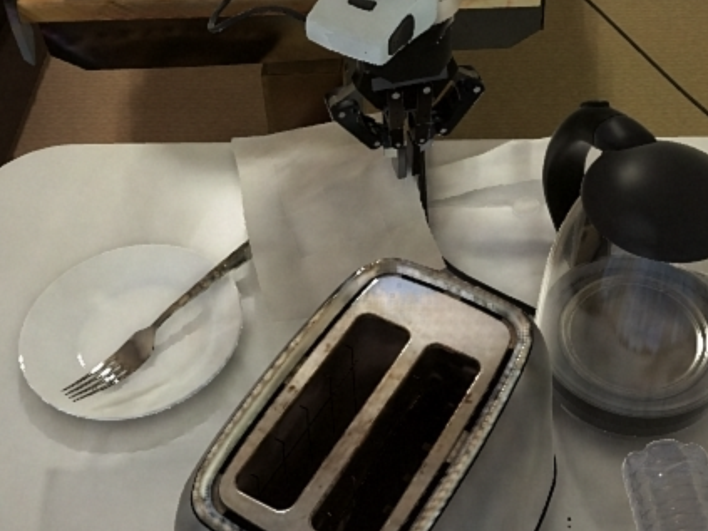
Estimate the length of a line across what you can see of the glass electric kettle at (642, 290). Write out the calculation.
True span: about 22.5 cm
Opposite edges: (634, 436), (651, 134)
Span in the image = sqrt((651 - 634)^2 + (436 - 134)^2) = 302 px
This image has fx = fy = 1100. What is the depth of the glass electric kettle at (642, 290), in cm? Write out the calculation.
Distance = focal length * true span / span in the image = 1100 * 22.5 / 302 = 82.0 cm
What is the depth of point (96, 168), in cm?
102.8
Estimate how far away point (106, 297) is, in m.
0.91
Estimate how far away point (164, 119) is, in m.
2.19
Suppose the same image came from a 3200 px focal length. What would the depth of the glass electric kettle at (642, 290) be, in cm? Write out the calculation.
Distance = focal length * true span / span in the image = 3200 * 22.5 / 302 = 238.4 cm
